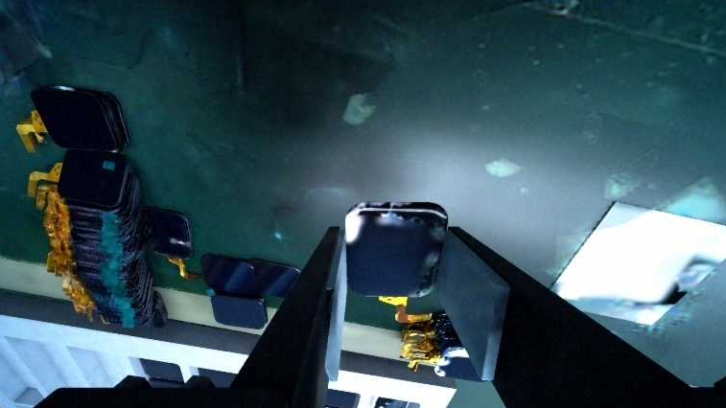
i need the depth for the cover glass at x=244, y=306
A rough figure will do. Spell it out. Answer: twenty centimetres
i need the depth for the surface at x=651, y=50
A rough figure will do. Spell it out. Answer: twelve centimetres
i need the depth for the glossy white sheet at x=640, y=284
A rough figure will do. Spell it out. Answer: seventeen centimetres
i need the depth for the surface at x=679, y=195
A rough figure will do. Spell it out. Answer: fourteen centimetres
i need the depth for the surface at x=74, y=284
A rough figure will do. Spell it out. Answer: nineteen centimetres
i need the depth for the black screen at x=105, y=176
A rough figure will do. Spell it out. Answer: fifteen centimetres
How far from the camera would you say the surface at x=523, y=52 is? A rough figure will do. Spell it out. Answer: twelve centimetres
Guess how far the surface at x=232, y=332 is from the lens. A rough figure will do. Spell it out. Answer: twenty-three centimetres
